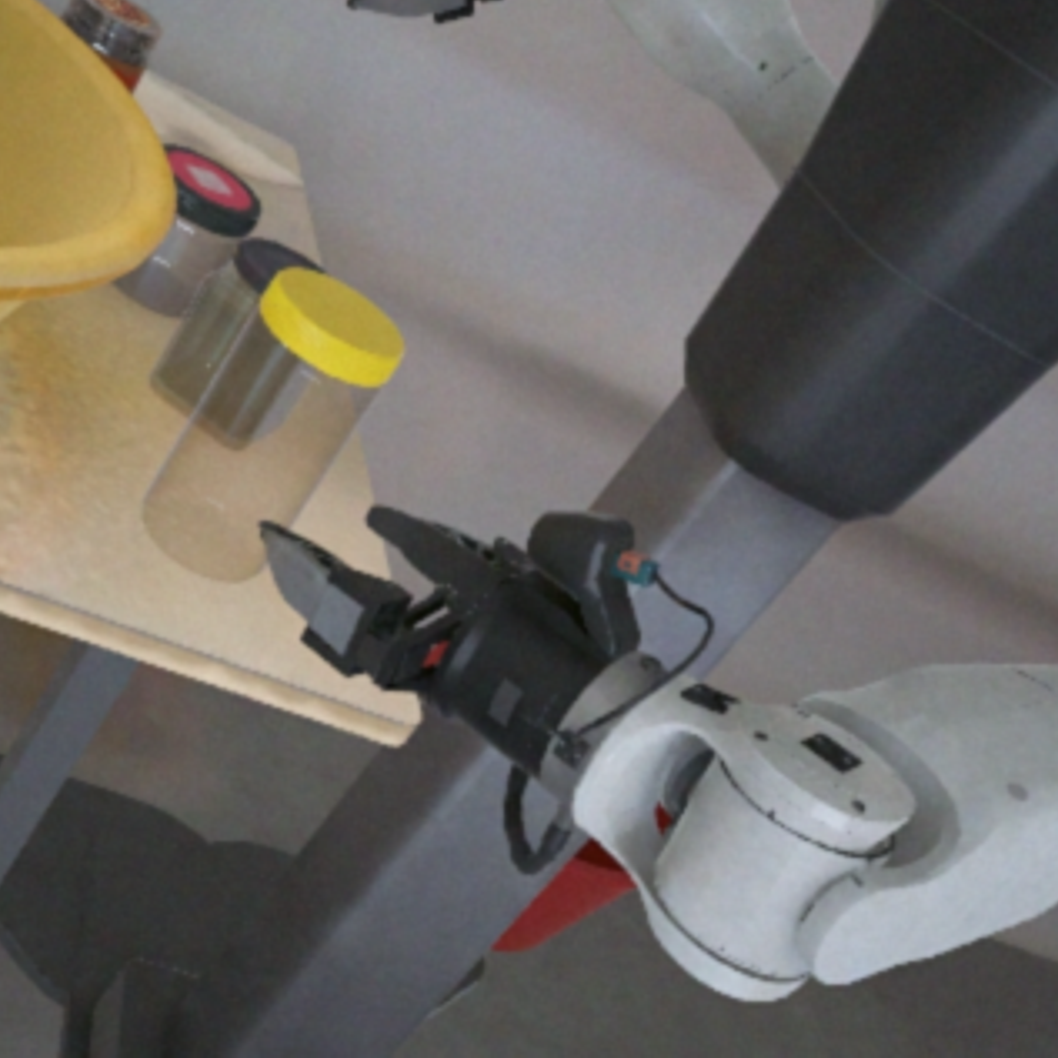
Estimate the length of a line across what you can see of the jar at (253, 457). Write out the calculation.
Actual size ≈ 7.3 cm
Opposite edges: (190, 416), (313, 496)
Size in pixels = √((313 − 190)² + (496 − 416)²) = 147 px
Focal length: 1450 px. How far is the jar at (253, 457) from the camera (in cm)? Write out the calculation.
Depth = focal length × actual size / size in pixels = 1450 × 7.3 / 147 = 72.0 cm
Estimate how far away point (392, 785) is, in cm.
103.0
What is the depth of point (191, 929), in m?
1.431
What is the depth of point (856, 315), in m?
0.767
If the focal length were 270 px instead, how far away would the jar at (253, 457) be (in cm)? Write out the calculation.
Depth = focal length × actual size / size in pixels = 270 × 7.3 / 147 = 13.4 cm
